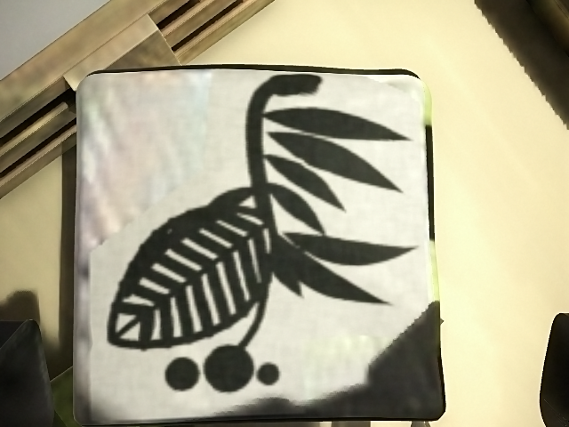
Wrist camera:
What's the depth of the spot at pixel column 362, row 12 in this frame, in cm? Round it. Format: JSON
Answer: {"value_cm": 19}
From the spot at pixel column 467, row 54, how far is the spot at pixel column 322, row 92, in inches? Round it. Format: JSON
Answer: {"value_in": 4}
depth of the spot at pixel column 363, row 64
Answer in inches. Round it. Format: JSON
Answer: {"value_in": 8}
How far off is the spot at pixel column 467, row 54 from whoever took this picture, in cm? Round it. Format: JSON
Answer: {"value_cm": 19}
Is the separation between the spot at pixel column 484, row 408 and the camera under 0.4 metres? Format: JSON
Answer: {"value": true}
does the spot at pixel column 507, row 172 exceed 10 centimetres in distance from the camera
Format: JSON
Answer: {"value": true}
